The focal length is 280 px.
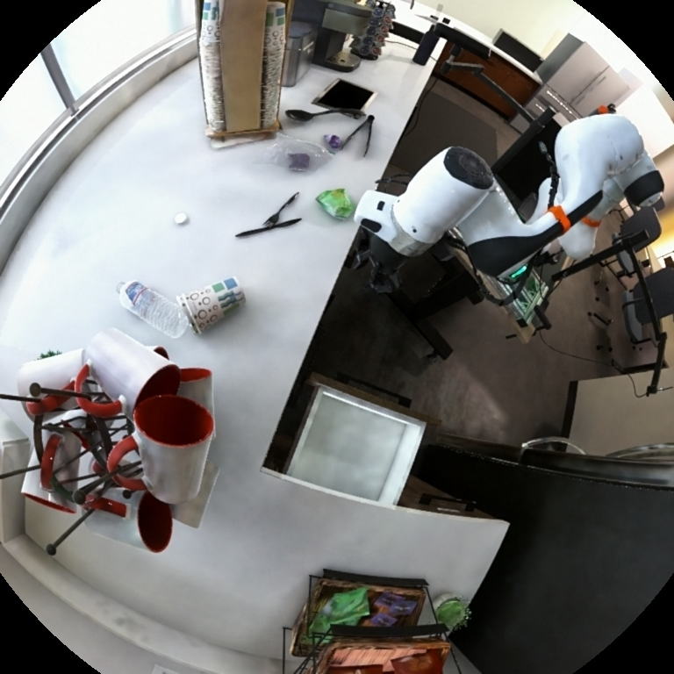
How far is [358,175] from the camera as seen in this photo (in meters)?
0.715

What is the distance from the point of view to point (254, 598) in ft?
1.467

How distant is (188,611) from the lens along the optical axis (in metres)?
0.396

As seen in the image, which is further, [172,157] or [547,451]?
[547,451]

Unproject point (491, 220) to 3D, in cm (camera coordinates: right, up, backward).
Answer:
(21.3, 16.0, -32.7)

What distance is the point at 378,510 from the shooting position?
0.555m

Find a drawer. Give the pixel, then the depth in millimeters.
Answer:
(345, 431), 717 millimeters

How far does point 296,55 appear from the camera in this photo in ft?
2.026

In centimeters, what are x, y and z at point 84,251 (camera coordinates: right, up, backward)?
(-66.4, 22.5, -51.2)

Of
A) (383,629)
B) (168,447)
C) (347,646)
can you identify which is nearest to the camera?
(168,447)

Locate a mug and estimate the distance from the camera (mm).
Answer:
(169, 457), 225 mm

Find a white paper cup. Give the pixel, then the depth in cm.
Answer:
[213,297], 49.9 cm

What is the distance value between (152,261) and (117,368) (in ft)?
1.384

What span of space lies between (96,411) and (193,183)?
2.102ft

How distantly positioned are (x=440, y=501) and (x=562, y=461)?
431 mm

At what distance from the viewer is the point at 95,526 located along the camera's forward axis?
208 mm

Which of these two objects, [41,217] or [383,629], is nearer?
[383,629]

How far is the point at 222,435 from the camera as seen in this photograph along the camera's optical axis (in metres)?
0.521

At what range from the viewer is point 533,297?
2.972 feet

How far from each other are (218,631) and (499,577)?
2.906ft
